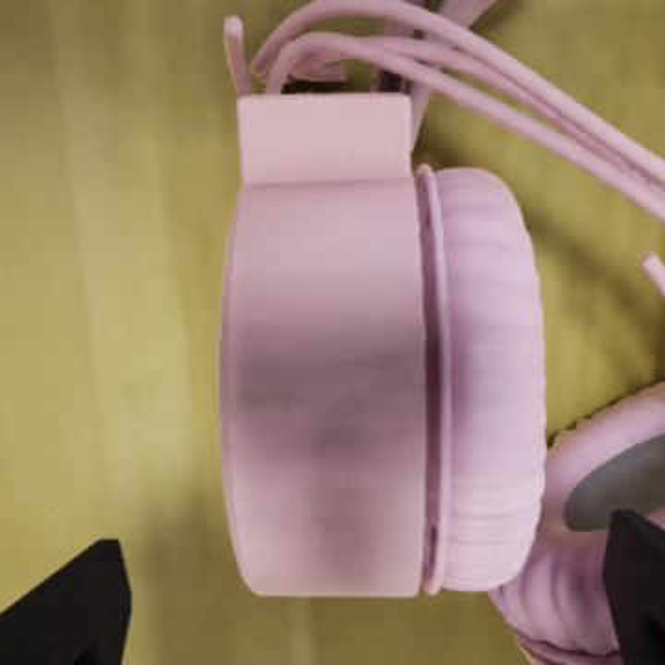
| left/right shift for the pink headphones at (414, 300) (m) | 0.008 to the right |
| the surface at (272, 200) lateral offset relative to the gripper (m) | 0.016 to the left |
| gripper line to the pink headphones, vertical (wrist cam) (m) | 0.035 up |
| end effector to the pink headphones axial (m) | 0.019 |
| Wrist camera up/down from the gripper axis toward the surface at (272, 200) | up |
